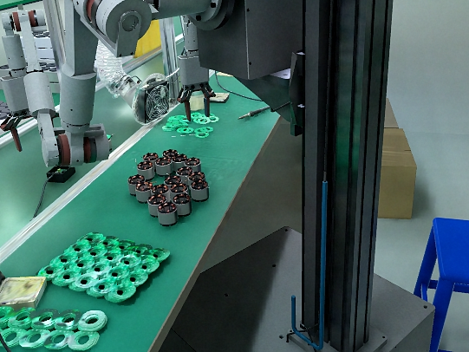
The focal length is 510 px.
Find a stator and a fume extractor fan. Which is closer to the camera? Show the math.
Stator: pixel (142, 196), depth ≈ 122.7 cm
Fume extractor fan: pixel (153, 88), depth ≈ 164.4 cm
Depths: 122.7 < 164.4
Closer: stator
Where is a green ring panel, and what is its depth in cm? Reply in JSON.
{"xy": [102, 246], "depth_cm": 104.9}
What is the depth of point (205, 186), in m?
1.225
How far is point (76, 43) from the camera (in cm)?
92.5
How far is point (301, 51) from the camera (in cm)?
98.3
